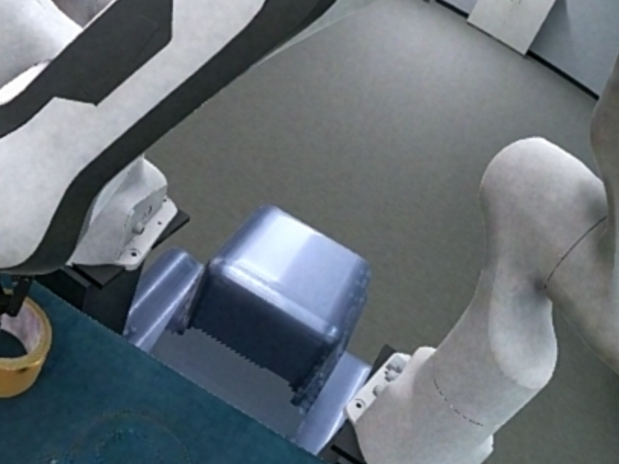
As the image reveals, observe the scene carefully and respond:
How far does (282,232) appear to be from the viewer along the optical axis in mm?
866

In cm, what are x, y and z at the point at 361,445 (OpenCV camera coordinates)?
(6.4, 24.2, 65.1)

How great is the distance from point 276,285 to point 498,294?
0.330 m

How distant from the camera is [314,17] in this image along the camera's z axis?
0.238 metres

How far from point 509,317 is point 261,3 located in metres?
0.397

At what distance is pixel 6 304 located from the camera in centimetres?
48.6

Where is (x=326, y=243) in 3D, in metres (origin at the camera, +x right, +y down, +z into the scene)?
(0.026, 0.017, 0.891)

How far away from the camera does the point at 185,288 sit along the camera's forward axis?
1.244 meters

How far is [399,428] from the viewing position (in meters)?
0.615

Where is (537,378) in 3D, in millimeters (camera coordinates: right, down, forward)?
(221, 134, 529)

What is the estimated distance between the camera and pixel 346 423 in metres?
0.671

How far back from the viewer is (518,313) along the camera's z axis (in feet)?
1.730

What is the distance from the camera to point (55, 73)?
9.30 inches

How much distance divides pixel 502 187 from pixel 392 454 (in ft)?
1.021

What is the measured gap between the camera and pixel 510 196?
0.507 meters

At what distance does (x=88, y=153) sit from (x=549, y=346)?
0.466m
